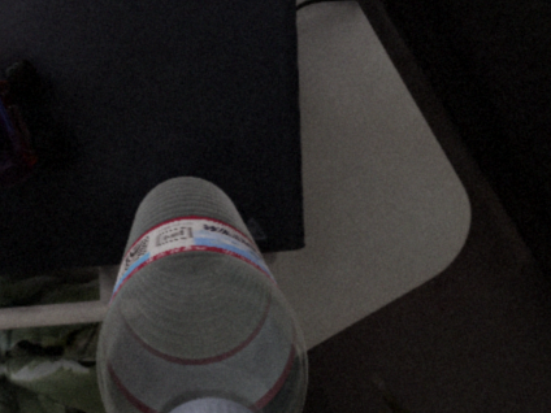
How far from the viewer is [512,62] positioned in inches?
35.30

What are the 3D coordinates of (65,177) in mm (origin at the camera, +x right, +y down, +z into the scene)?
(-134, -18, 249)

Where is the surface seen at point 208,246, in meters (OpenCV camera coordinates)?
(-0.025, 0.013, 0.144)

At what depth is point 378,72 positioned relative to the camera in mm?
489

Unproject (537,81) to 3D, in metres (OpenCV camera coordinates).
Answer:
(0.436, -0.233, 0.908)

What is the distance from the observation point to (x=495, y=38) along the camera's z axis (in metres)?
0.881

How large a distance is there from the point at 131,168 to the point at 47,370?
34.9 cm

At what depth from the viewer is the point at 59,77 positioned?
0.755ft

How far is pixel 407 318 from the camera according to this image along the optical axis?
1.522 m

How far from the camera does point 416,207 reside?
1.792 feet

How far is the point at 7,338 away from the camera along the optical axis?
0.427 meters

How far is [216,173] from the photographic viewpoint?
0.890 ft

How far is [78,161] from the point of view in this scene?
248 millimetres

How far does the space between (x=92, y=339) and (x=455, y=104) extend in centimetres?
104.8
